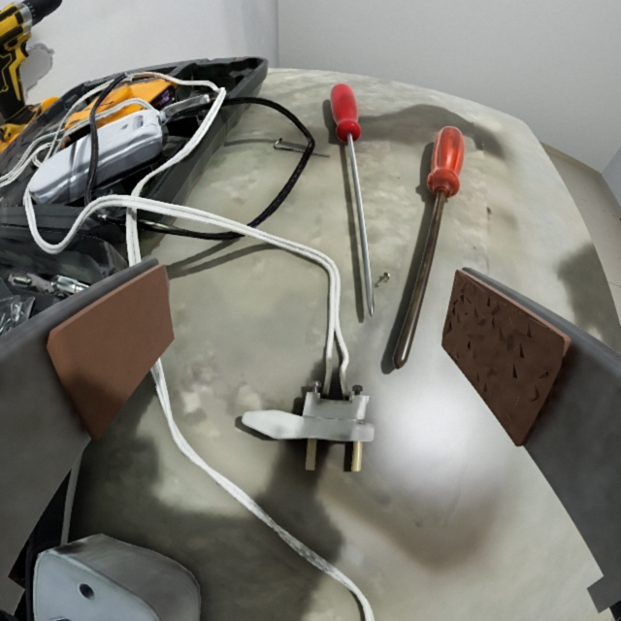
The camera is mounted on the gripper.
Q1. Now find how far point [508, 143] is from the white cable near [132, 248].
A1. 385 millimeters

Q2. Relative to the camera, is the white cord near [20, 167] farther off than point [386, 319]?
A2. yes

Q3. Tell me the distance from the viewpoint to the black cord near [300, 166].
A3. 213 millimeters

Q4. which of point [116, 166] and the white cable near [132, 248] does the camera see from farther away
A4. point [116, 166]

